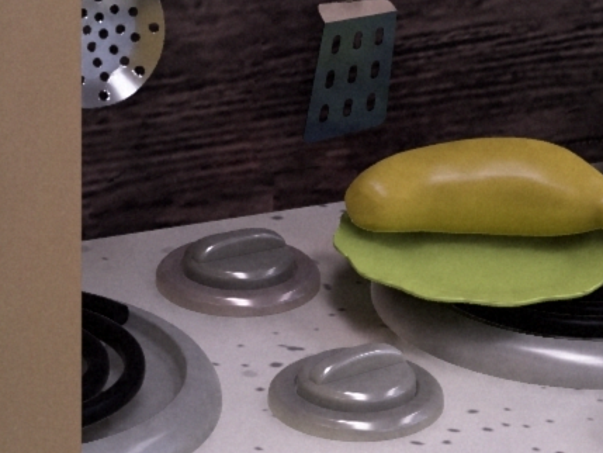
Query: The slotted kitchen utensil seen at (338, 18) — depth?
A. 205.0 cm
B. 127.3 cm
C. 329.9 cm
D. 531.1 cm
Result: B
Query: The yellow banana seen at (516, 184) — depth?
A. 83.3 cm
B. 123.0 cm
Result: B
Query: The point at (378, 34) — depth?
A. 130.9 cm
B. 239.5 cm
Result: A
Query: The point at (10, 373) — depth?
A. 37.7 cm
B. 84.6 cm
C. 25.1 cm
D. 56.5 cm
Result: B
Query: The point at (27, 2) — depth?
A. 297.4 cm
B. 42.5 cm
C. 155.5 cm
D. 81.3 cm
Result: D
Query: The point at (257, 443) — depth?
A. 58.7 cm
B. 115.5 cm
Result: B
